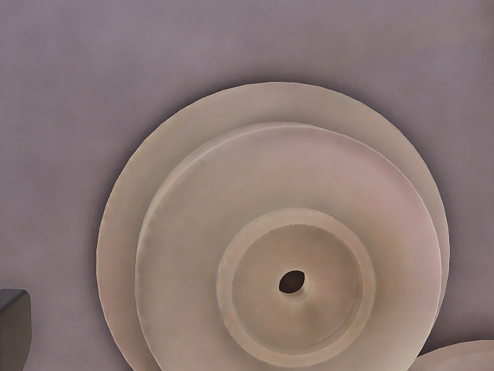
Question: Identify whether pixel x=364, y=325 is left or right of the gripper in the image.
Answer: Right

Question: Looking at the wrist feed, should the fingers be moved up or down to point at the small disc at x=291, y=204?
Answer: Up

Question: Is pixel x=203, y=169 within a radius of 2 in around the gripper fingertips? True or false?
Answer: True

